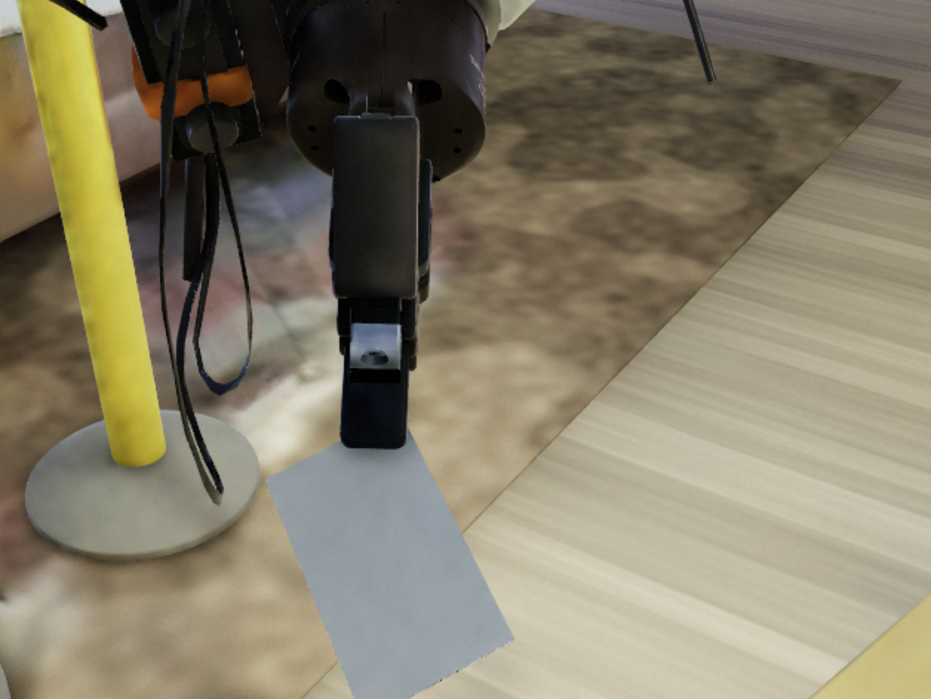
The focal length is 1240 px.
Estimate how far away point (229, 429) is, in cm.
196.2
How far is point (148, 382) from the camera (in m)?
1.76
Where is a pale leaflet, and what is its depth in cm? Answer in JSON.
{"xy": [346, 535], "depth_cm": 40.0}
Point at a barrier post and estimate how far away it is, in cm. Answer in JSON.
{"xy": [141, 477], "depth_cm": 180.7}
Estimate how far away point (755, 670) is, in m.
1.58
